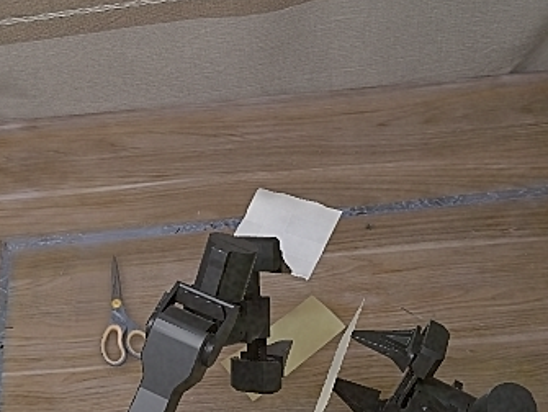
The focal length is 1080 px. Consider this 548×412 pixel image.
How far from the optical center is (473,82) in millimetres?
1982

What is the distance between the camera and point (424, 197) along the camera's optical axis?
6.068 ft

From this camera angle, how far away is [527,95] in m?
1.961

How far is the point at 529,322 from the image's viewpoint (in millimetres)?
1715

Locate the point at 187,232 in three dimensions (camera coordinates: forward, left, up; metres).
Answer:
(1.823, 0.147, -0.046)

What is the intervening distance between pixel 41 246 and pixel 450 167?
710 mm

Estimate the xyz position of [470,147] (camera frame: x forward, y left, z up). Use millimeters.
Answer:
(1903, -334, 100)

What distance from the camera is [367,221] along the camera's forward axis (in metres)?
1.826

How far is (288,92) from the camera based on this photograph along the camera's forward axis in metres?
1.988

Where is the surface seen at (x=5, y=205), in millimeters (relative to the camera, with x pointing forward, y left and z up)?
(1865, 471, 2)

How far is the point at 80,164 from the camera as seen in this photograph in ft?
6.265

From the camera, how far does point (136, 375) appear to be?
168.0 centimetres

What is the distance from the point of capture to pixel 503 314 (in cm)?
172.4
